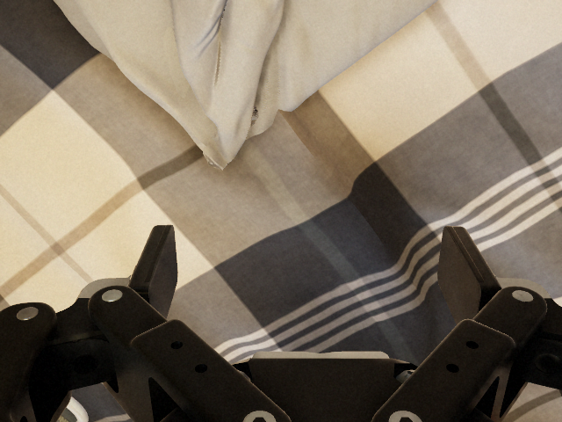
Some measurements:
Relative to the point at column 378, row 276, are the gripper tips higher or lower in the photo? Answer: Higher
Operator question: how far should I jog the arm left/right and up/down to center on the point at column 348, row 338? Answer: Right: 41 mm, down: 178 mm
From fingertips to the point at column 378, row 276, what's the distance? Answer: 205 mm
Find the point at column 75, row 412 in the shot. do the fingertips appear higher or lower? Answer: Higher
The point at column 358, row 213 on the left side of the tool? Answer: No
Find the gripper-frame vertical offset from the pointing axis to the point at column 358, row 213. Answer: Down: 68 mm
